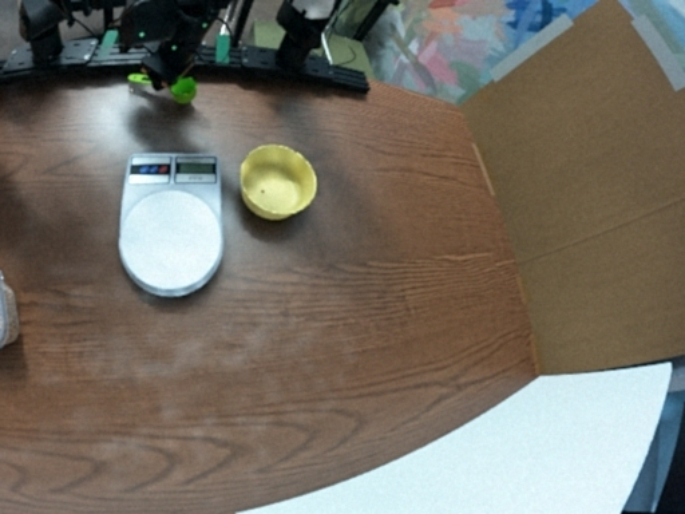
The camera depth at the spot at <11, 158> is 308 mm.
Out of the white kitchen scale near <151, 245> and the spot at <80, 28>, closest to the camera is the white kitchen scale near <151, 245>.
Checking the yellow bowl near <286, 197> against the spot at <86, 240>, the farther from the camera turns out to be the yellow bowl near <286, 197>.
Between the spot at <440, 181> and the green measuring spoon near <183, 90>, the nearer to the camera turns out to be the green measuring spoon near <183, 90>.
The range from the camera to the spot at <369, 245> is 569 mm.
The camera is separated from the spot at <240, 198> by 483 mm.
Relative to the camera, the spot at <440, 450> sits at a depth of 466 mm.
A string stretched from the green measuring spoon near <183, 90> to the white kitchen scale near <151, 245> would measure 296 mm.
